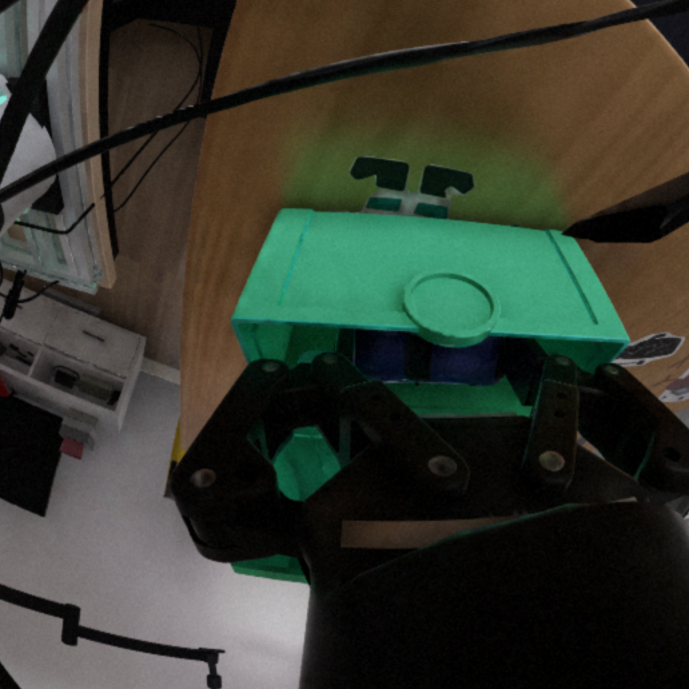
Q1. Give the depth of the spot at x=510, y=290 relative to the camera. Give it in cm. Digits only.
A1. 12.5

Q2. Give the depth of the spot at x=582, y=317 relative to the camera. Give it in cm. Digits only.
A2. 11.8

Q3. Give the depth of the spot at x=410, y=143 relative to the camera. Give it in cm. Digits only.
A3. 12.2

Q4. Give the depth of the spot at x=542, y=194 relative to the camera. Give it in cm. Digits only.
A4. 13.2

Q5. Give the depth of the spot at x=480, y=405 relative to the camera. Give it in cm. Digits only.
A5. 17.8

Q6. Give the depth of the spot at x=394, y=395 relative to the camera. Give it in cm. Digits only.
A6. 9.6

